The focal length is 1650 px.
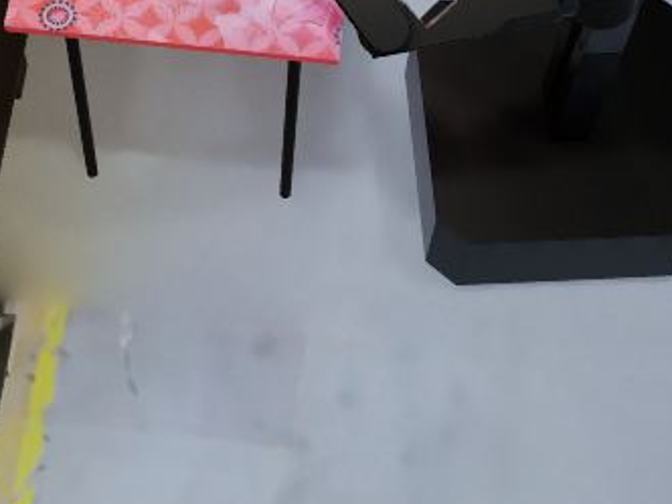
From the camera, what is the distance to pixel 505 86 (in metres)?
3.600

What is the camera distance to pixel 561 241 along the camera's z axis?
135.99 inches

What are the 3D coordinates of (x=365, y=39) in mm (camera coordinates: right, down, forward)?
(49, -354, 2755)

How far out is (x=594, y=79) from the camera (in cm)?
332.1

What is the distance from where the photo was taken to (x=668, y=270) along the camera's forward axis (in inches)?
142.92

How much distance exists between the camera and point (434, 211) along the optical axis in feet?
11.405

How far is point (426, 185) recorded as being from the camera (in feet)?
11.735

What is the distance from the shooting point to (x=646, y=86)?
362.2 cm

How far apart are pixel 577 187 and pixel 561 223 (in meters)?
0.095

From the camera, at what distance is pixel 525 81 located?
142.04 inches

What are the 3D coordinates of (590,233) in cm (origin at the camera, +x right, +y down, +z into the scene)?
(52.9, -3.8, 345.8)

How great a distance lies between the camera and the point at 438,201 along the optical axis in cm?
346.9

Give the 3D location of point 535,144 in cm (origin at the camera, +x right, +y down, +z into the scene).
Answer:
(42.5, -22.9, 354.2)
